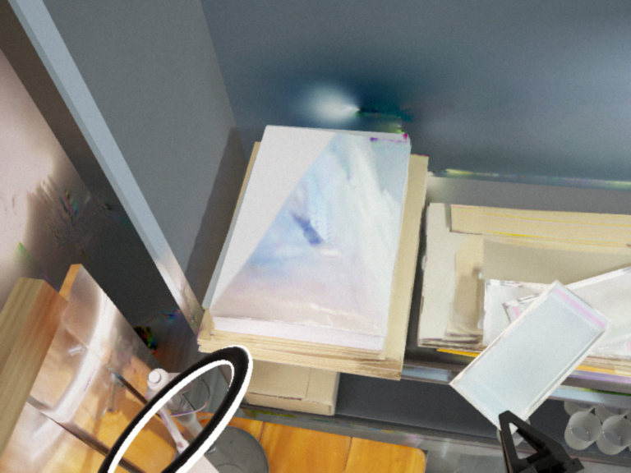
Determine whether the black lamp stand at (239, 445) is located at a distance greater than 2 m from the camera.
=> no
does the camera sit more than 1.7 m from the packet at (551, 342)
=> no
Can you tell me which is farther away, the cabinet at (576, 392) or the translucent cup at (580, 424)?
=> That's the translucent cup.
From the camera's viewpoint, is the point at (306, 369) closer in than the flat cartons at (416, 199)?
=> no
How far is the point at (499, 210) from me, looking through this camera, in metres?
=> It's about 1.077 m away.
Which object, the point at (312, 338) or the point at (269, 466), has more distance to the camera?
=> The more distant is the point at (269, 466).
